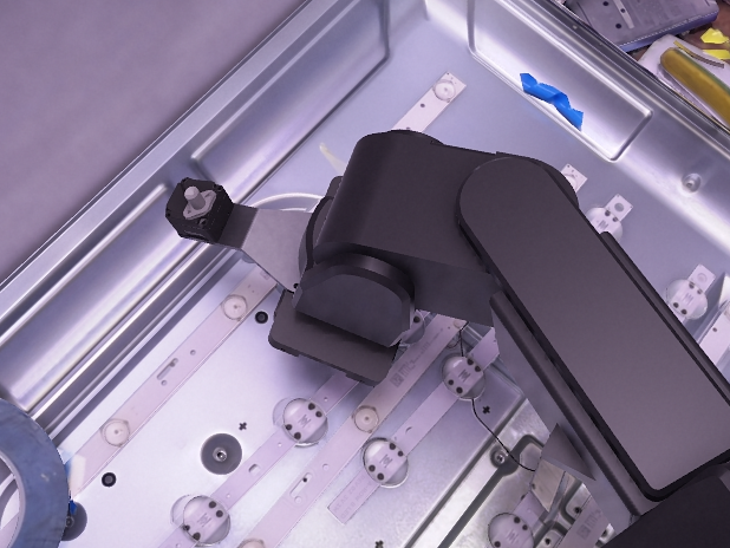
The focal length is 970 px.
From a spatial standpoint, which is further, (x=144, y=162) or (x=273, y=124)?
(x=273, y=124)

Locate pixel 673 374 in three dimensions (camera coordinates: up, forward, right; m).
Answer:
(-0.036, 0.346, 0.110)

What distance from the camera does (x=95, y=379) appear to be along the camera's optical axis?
23.23 inches

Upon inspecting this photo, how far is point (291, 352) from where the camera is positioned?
0.507 m

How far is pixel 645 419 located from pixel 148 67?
355mm

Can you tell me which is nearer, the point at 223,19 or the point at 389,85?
the point at 223,19

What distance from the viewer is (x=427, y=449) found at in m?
0.597

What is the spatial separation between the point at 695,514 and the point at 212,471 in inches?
13.36

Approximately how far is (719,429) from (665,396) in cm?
2.1

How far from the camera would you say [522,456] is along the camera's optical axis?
1.980ft

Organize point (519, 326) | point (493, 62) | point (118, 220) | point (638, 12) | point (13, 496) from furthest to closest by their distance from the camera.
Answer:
point (638, 12) > point (493, 62) > point (118, 220) > point (13, 496) > point (519, 326)

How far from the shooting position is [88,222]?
0.586 m

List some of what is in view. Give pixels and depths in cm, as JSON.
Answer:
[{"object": "white led strip", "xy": [126, 424], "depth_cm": 57.8}, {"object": "blue tape roll", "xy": [32, 455], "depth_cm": 55.2}]

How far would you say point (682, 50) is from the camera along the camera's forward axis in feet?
2.505

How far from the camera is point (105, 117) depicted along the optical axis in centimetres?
55.4

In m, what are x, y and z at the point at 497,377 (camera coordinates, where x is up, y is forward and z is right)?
(-0.066, 0.618, 0.085)

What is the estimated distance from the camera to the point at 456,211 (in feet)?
1.297

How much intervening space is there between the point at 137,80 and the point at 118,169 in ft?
0.220
